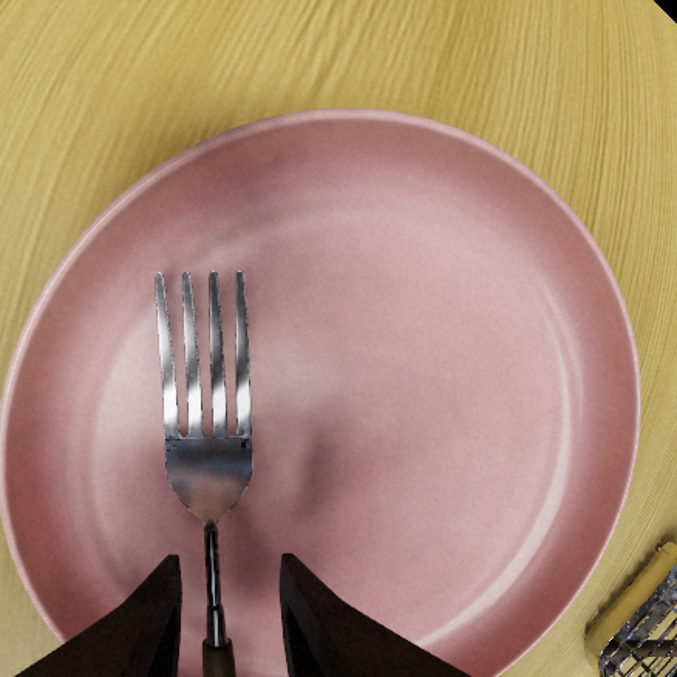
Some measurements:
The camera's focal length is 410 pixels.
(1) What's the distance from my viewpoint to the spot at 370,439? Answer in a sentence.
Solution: The spot at 370,439 sits about 12.2 centimeters away.
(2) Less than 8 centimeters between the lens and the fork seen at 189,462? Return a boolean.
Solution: False
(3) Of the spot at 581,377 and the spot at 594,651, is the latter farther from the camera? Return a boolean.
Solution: True
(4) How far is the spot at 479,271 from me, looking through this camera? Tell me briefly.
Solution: About 12.7 centimeters from the camera.
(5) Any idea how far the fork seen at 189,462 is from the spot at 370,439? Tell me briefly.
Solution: Straight line: 5.4 centimeters.
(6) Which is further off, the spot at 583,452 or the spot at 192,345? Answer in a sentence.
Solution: The spot at 583,452 is farther.
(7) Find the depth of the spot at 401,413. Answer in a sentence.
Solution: Its depth is about 12.4 centimeters.
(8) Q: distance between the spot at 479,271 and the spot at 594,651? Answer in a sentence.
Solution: That's roughly 24.3 centimeters.
